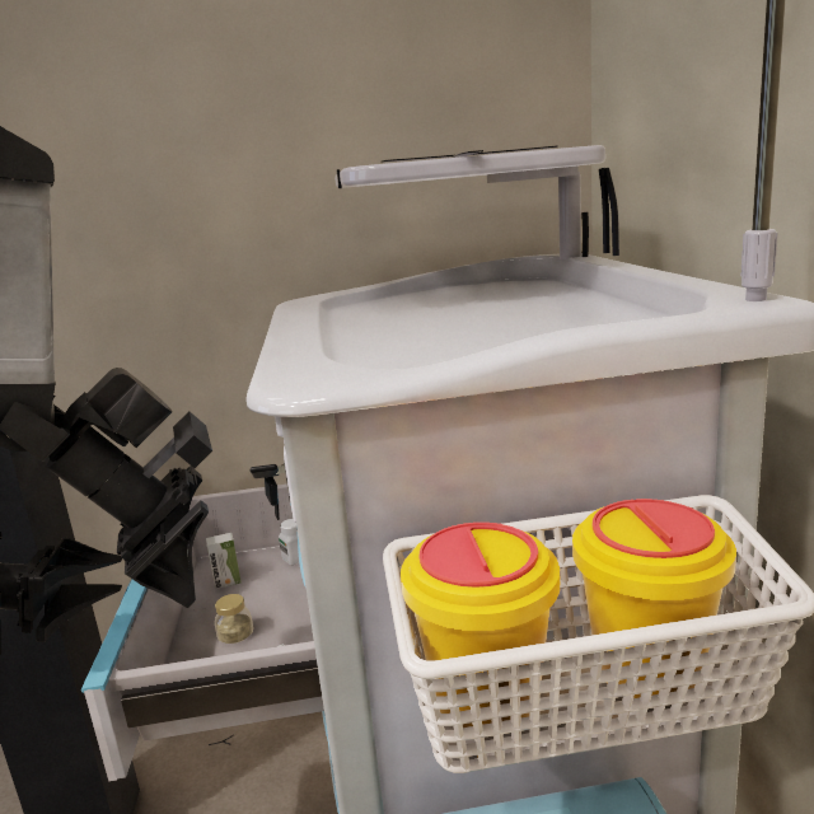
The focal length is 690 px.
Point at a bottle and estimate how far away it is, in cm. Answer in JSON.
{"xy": [232, 630], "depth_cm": 89.5}
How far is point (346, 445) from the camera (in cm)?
60.7
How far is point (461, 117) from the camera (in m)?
1.264
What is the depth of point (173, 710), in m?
0.707
